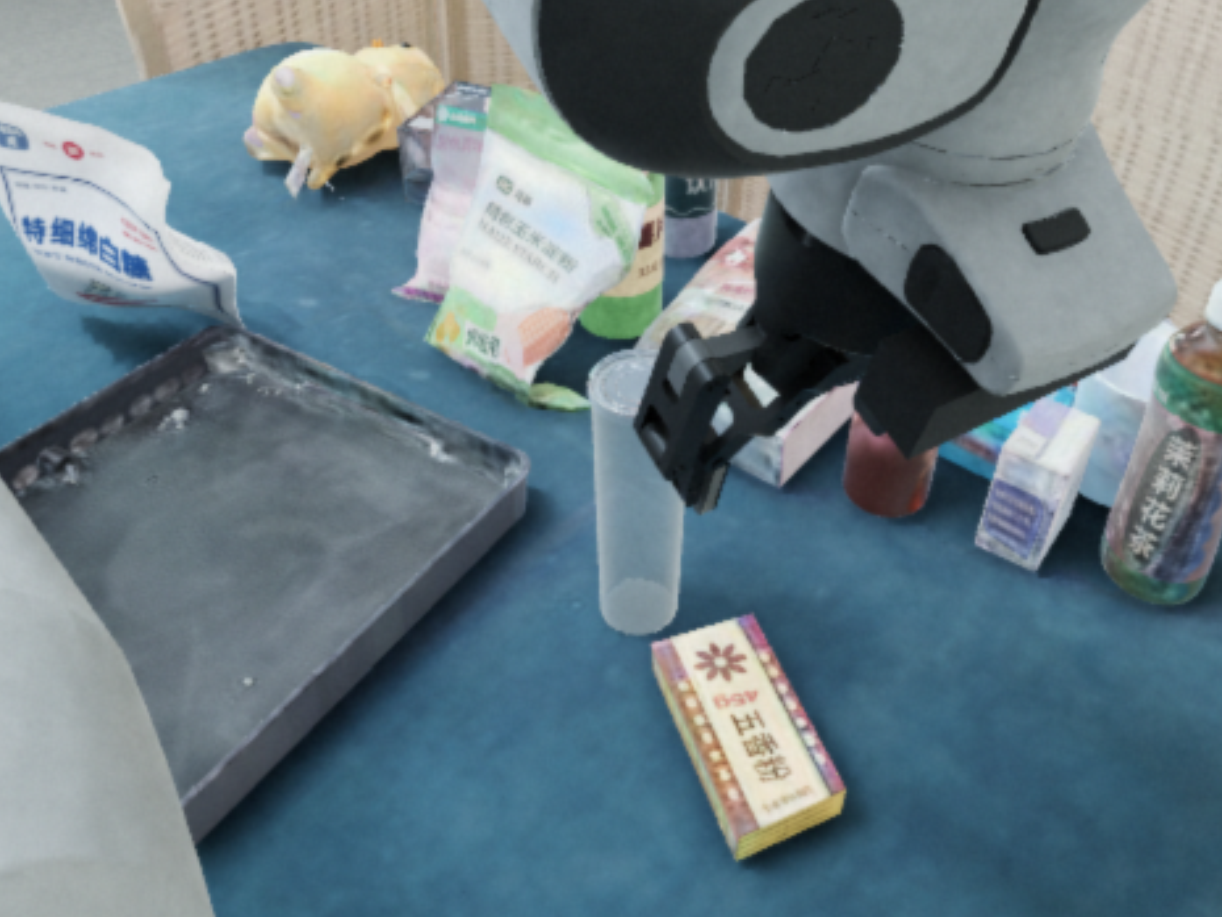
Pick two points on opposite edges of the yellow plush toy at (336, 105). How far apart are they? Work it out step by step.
Real span ≈ 19.3 cm
Edges: (256, 157), (422, 50)
Span in pixels = √((422 - 256)² + (157 - 50)²) = 197 px
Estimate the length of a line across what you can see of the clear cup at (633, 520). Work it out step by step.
Real span ≈ 4.5 cm
Edges: (597, 522), (683, 518)
Span in pixels = √((683 - 597)² + (522 - 518)²) = 86 px
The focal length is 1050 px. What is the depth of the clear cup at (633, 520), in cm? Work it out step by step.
Depth = focal length · real span / span in pixels = 1050 · 4.5 / 86 = 54.9 cm
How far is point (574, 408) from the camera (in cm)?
74.1
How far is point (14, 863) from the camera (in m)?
0.116
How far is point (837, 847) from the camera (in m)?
0.500
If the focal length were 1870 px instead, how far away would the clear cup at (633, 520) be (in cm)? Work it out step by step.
Depth = focal length · real span / span in pixels = 1870 · 4.5 / 86 = 97.8 cm
